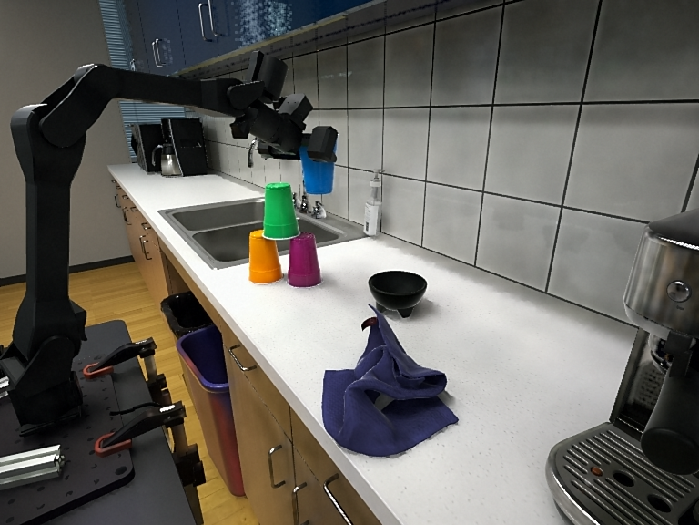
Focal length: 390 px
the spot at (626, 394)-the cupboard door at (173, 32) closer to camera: the spot at (626, 394)
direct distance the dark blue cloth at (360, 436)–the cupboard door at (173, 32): 186.7 cm
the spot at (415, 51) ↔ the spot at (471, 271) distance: 61.6 cm
